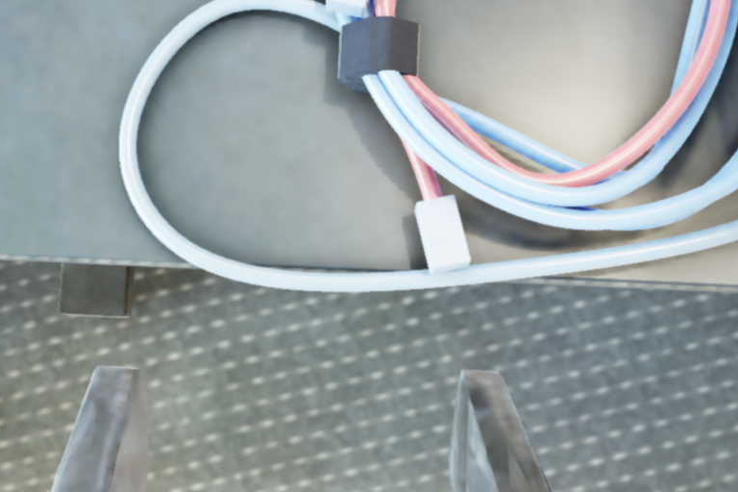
The remaining forward travel before the fingers are even with the surface at column 472, row 1 is 169 mm.
Horizontally, the surface at column 472, row 1 is offset from the gripper to the right.
Aligning the TCP with the surface at column 637, row 167 requires a shift to the right.
The estimated depth of the surface at column 637, row 167 from the camera is 248 mm.
On the wrist cam picture, the surface at column 472, row 1 is away from where the fingers aim, vertically, by 27 mm up.
